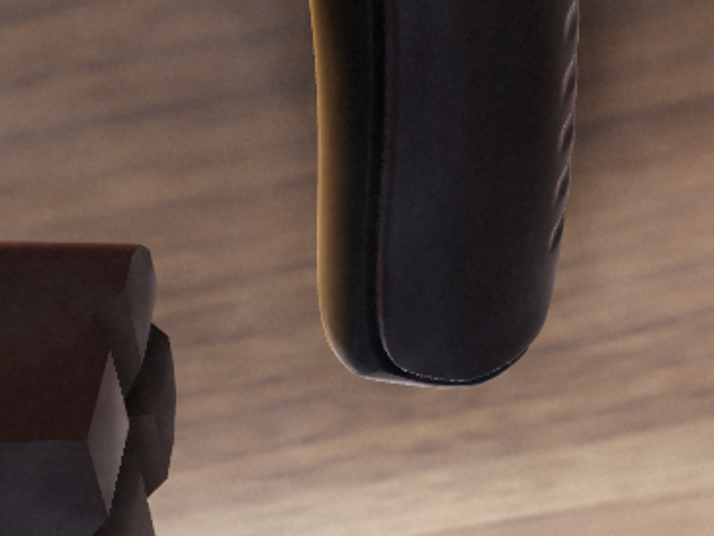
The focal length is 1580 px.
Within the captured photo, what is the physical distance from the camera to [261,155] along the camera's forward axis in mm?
146

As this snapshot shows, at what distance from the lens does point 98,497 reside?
3.43 inches

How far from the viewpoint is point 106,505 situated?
0.288ft

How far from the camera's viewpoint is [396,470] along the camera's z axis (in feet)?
0.58

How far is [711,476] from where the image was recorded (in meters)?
0.17

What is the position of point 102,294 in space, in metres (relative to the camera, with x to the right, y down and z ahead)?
(-0.014, 0.001, 0.091)

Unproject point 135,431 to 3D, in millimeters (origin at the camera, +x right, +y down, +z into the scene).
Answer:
(-13, 10, 99)

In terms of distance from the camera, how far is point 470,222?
117 mm

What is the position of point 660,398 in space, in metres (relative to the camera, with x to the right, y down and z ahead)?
(0.032, 0.014, 0.167)

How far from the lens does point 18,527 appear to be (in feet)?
0.29

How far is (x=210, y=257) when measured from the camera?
156 mm

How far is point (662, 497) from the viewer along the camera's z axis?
179mm
